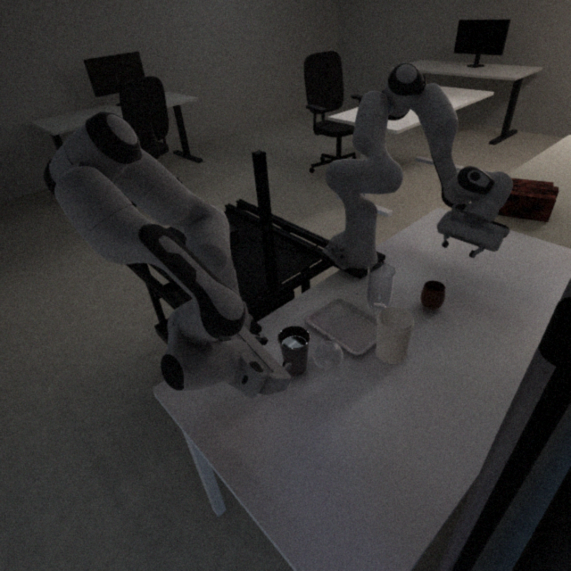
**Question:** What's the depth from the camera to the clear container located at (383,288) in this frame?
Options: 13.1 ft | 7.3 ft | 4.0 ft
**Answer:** 4.0 ft

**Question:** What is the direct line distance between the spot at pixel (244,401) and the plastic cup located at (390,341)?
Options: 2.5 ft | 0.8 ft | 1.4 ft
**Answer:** 1.4 ft

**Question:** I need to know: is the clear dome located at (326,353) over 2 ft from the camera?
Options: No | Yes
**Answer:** Yes

